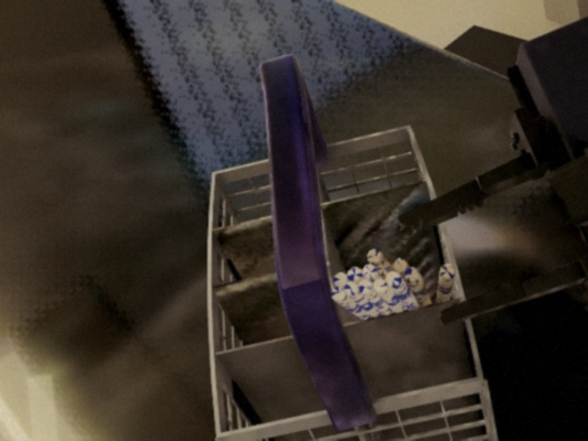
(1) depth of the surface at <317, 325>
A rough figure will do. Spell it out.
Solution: eighteen inches
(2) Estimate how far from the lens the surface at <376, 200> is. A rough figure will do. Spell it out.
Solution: twenty-four inches
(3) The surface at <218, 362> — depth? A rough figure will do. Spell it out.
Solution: twenty-two inches
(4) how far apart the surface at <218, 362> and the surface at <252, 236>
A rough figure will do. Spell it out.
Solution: four inches
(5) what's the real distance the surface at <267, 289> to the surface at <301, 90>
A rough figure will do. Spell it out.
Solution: five inches
